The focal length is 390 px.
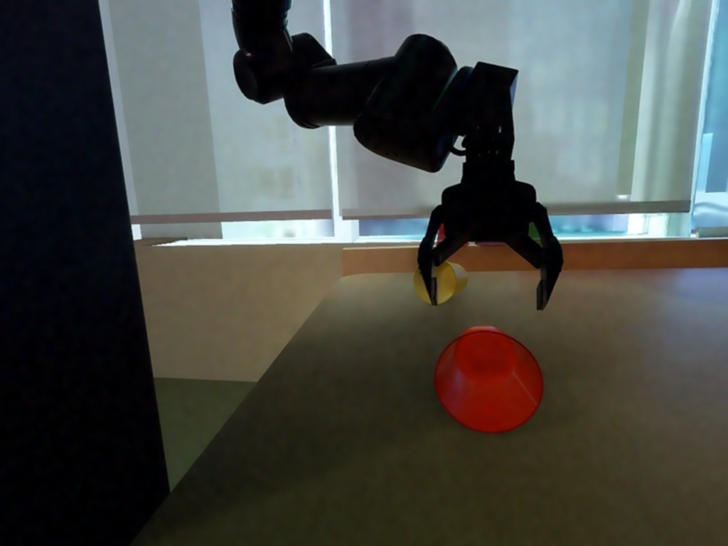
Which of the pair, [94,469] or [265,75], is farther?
[265,75]

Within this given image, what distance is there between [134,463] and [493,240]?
360mm

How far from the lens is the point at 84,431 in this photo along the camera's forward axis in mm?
235

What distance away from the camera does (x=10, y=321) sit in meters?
0.191

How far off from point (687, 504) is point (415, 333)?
0.315 meters

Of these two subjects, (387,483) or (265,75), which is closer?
(387,483)

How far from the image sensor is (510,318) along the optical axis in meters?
0.551

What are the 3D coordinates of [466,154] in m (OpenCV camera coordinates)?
(0.098, -0.113, 0.368)

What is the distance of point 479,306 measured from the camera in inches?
24.27

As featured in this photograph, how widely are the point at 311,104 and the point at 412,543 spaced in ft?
1.612

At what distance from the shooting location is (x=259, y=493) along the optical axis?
0.236 meters

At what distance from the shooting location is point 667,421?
0.970 ft

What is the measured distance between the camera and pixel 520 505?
22.0 centimetres

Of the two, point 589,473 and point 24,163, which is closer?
point 24,163

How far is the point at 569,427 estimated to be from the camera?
292 mm

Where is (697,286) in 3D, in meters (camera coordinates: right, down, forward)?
(0.599, 0.025, 0.694)

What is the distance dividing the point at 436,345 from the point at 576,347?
15.9 centimetres
